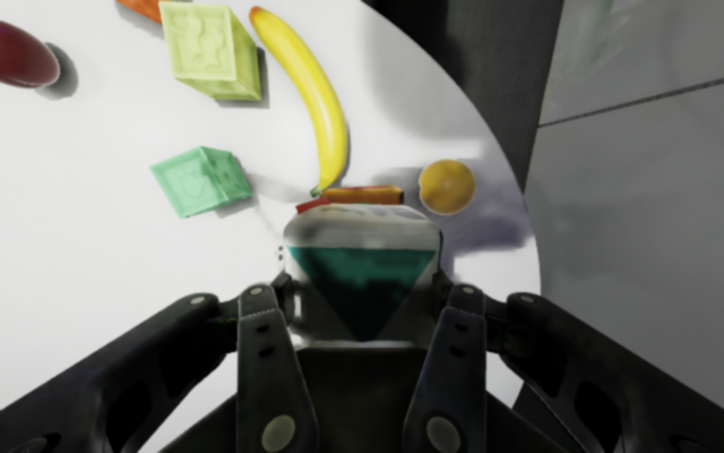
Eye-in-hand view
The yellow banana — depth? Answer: 199 millimeters.
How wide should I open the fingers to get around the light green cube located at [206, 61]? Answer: 79 millimeters.
